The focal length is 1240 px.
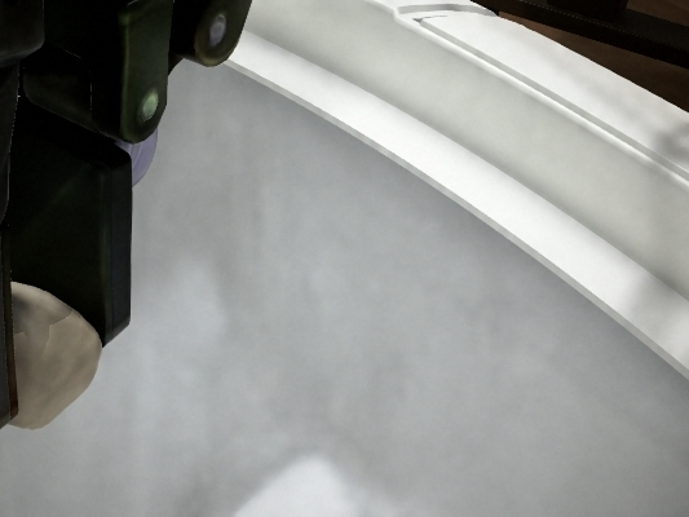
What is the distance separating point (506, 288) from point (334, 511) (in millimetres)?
97

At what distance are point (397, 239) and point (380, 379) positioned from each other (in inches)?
1.67

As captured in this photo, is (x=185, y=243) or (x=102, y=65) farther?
(x=185, y=243)

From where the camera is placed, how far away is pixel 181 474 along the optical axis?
16.09 inches

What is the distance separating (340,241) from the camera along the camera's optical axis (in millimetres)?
341

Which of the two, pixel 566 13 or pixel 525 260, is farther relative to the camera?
pixel 566 13

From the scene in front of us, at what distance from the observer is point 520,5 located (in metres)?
1.585

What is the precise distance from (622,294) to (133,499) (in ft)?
0.736

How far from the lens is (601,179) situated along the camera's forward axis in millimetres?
255

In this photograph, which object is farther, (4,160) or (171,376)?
(171,376)

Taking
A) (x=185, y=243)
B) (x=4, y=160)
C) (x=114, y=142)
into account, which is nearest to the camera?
(x=4, y=160)

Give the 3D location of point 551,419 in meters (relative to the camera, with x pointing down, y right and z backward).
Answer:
(0.038, 0.049, -0.296)

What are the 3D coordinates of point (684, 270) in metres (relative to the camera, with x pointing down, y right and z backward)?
(0.002, 0.067, -0.243)

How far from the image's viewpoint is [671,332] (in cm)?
23.6

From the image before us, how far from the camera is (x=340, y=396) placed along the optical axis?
356 mm

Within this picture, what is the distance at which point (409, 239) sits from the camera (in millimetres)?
322

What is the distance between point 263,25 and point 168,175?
0.220ft

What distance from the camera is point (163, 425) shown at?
1.320 feet

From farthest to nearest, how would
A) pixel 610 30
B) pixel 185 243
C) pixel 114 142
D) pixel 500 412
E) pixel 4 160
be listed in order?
pixel 610 30 → pixel 185 243 → pixel 500 412 → pixel 114 142 → pixel 4 160

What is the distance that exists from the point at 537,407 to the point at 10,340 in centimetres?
15.5

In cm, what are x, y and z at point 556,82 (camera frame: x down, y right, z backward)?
(-3.8, 4.5, -26.5)

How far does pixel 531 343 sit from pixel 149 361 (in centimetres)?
14.4

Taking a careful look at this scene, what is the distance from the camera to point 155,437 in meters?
0.405
